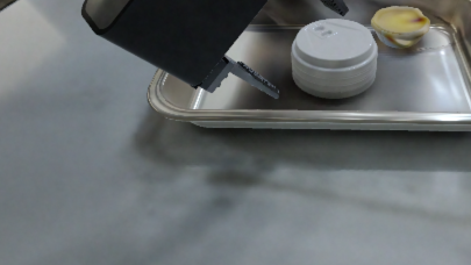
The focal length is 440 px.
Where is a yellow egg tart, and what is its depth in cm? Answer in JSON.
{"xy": [406, 26], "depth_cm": 51.9}
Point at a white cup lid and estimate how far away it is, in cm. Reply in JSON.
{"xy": [345, 56], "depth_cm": 43.7}
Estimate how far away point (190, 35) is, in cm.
26.4
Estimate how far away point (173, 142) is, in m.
0.42
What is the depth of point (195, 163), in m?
0.40
